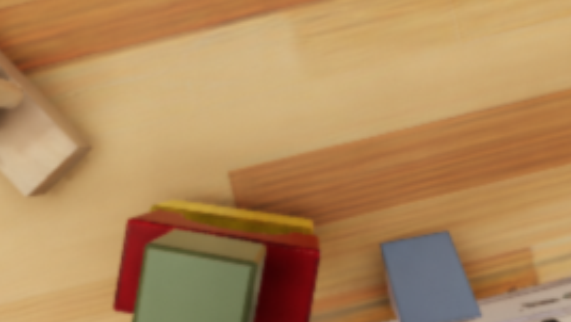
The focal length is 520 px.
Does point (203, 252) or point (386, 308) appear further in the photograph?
point (386, 308)

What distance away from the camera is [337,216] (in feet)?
0.720

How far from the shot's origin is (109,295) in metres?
0.224

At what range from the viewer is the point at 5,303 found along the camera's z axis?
0.226 metres

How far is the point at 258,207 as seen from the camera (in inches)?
8.70

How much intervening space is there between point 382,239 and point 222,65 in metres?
0.100

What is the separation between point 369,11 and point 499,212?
0.331 ft

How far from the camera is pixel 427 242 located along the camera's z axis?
0.699 feet

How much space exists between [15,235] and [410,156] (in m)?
0.170

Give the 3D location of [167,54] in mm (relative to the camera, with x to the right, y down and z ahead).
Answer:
(-49, -45, 223)

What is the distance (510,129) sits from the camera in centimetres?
21.6

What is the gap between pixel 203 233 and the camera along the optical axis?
6.39 inches

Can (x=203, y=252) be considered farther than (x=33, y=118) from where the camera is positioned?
No

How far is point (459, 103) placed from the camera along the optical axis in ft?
0.712

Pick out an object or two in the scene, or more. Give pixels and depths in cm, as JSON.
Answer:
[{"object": "wooden plank", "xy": [39, 129], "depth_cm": 21.0}, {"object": "green block", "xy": [214, 306], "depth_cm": 13.3}]

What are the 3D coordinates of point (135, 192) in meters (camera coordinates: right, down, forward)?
(-0.063, 0.014, 0.224)

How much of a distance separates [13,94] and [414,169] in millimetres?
160
